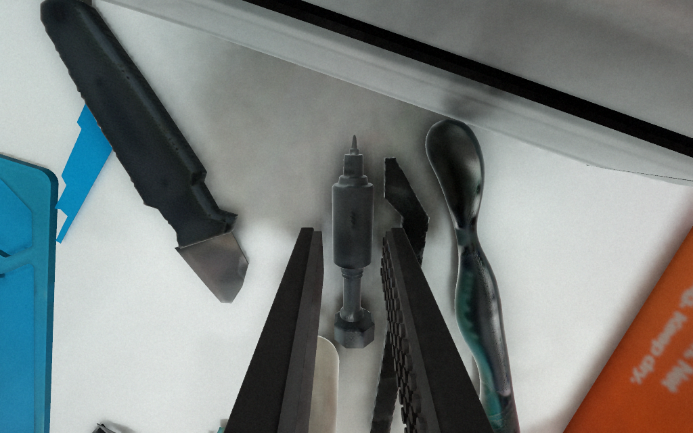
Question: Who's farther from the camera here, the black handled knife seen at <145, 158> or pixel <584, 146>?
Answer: The black handled knife seen at <145, 158>

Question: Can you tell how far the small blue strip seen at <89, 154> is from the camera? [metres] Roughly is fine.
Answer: 0.11 m

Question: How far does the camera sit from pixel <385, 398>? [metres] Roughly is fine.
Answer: 0.14 m

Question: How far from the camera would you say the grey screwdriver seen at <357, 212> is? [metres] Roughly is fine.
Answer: 0.10 m

